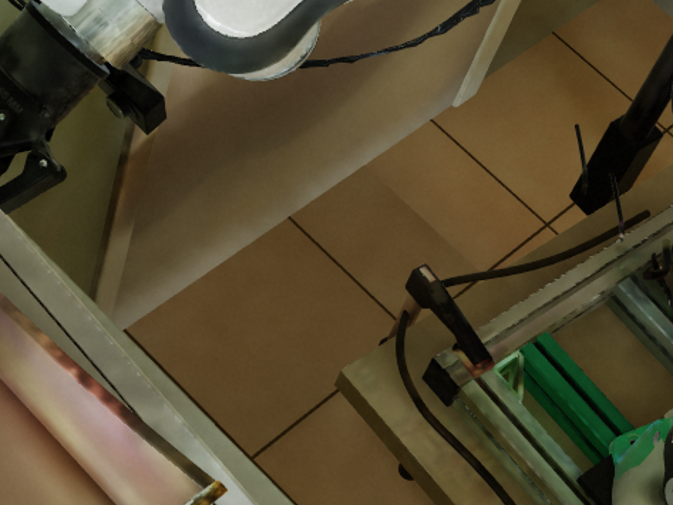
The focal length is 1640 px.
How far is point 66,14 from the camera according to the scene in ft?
3.798

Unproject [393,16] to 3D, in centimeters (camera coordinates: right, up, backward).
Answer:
(8.2, 34.0, -236.1)

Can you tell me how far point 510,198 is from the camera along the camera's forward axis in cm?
279.7

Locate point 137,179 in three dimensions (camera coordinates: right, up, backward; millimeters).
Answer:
(-253, 92, -2076)

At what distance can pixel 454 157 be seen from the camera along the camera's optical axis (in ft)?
9.253

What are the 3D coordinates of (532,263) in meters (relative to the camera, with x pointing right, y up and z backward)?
(0.204, -0.012, -1.697)

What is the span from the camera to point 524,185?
2821mm

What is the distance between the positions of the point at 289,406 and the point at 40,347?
5.039ft

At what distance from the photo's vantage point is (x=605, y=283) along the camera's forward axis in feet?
5.452

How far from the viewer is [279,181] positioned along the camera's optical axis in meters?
2.504

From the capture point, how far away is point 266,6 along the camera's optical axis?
107.1 cm

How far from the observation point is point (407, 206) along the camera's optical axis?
2731 millimetres

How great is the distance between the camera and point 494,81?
294.6 cm
